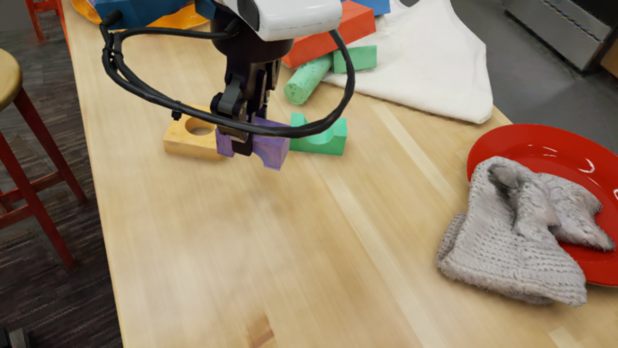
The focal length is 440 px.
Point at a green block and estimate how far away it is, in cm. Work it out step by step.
Position in the image: (298, 83)
Edges: (298, 68), (318, 82)
Size in pixels = √((318 - 298)² + (82 - 68)²) = 24 px
True size ≈ 3.6 cm
Distance = focal length · true size / size in pixels = 440 · 3.6 / 24 = 66.0 cm
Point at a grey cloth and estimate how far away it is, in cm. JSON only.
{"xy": [513, 254], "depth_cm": 47.5}
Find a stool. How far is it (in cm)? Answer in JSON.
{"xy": [34, 205], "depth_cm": 124.1}
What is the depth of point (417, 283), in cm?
48.1
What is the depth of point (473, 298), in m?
0.475
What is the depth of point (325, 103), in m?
0.664
